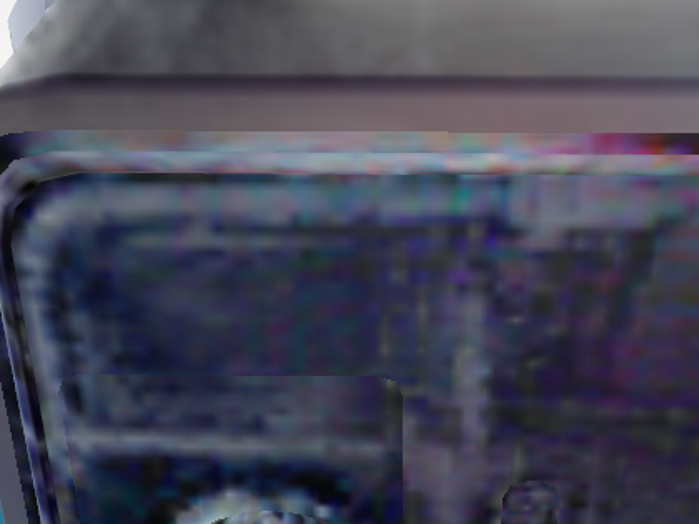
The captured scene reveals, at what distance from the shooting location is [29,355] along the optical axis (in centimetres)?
8.0

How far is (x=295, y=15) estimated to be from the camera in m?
0.08

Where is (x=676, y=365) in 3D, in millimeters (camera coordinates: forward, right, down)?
(78, 21, 7)

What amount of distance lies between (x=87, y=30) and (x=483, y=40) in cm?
2.6

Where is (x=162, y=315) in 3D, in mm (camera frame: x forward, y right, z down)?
(78, -12, 3)

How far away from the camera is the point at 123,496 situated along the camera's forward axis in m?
0.09

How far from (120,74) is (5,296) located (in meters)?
0.02

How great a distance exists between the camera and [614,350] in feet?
0.26

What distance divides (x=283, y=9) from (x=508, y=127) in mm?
21

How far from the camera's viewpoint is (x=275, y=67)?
7.4 cm

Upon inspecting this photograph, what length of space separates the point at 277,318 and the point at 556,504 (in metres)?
0.02

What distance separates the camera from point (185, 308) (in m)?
0.08

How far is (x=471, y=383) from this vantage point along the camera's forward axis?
0.08 metres

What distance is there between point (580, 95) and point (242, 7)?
0.085 feet

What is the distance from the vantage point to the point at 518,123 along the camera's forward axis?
2.82 inches

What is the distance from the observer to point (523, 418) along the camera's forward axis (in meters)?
0.08

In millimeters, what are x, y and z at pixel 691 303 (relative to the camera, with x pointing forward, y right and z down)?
(76, 22, 3)
